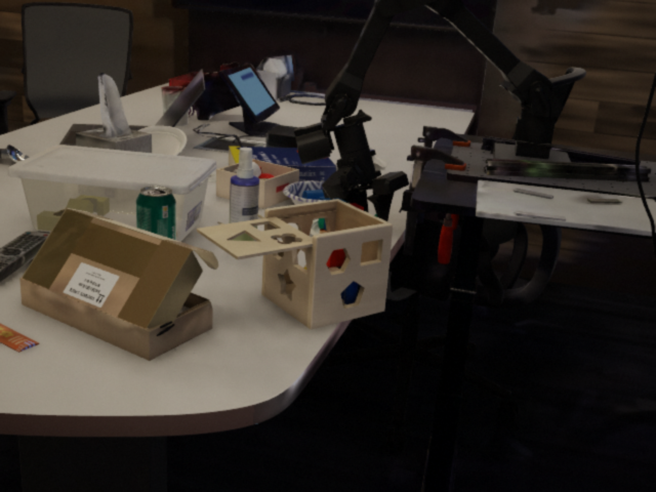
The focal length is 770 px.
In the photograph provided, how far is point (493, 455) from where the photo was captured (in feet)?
7.010

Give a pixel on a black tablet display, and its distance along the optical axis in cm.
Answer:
(248, 81), 232.9 cm

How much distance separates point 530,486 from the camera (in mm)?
2019

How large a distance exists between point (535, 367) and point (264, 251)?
1831mm

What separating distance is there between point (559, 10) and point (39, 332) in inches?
101.55

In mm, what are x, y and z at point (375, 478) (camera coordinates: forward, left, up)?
(2007, -124, -604)

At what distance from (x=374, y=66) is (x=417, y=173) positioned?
5.307 feet

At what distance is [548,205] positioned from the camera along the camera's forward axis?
124.5 cm

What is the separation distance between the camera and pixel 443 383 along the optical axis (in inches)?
64.20

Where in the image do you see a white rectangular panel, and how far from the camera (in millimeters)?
(546, 199), 1279 millimeters

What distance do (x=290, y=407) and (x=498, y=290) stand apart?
0.717 metres

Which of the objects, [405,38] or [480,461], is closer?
[480,461]

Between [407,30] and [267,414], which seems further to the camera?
[407,30]

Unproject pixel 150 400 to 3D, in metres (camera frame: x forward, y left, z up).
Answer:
(0.914, 0.211, -0.183)

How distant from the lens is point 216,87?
8.055 feet

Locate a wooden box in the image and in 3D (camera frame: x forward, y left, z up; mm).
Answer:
[357,231], at (1106, -42, 21)

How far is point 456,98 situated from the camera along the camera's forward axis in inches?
115.35

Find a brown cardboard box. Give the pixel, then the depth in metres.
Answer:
(66, 283), 1.075 metres

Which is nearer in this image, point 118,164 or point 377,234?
point 377,234

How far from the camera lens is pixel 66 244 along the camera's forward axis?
1.111 meters

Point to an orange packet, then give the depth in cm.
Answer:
(16, 337), 102.5 cm

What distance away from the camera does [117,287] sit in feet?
3.410
